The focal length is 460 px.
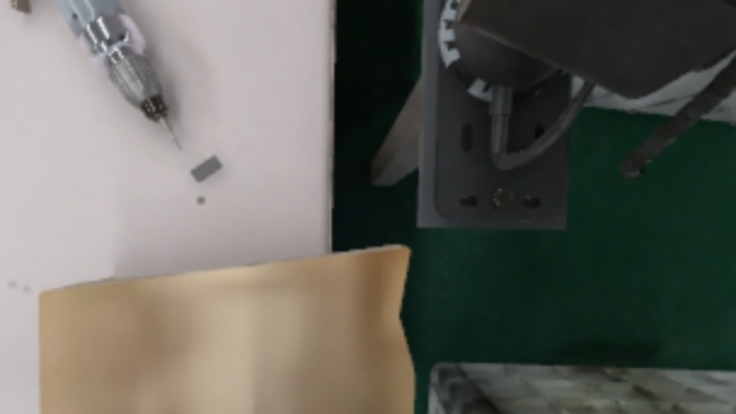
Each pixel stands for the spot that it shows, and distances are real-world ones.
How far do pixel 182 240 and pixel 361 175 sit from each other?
768 millimetres

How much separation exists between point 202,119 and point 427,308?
0.836 m

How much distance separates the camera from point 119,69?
249 millimetres

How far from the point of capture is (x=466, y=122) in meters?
0.262

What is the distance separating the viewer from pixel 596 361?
1.051m

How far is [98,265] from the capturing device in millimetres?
271

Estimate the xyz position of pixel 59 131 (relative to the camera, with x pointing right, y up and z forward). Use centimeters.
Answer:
(-18.6, 4.4, 27.2)

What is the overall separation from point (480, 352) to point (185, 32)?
94.2cm

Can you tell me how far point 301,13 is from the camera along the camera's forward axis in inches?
11.20

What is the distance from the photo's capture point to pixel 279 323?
0.211 metres

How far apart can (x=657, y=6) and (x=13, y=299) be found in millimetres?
339

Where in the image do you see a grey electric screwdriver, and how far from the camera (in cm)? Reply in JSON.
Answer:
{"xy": [95, 32], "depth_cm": 24.5}

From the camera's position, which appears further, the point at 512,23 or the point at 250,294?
the point at 250,294

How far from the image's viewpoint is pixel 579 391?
35.61 inches

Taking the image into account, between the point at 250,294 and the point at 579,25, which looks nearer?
the point at 579,25

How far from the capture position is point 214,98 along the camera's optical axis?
279 mm

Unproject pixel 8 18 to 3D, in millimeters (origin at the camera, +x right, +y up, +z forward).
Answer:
(-213, 110, 273)

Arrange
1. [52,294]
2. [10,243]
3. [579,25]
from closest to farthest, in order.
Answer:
[579,25] < [52,294] < [10,243]
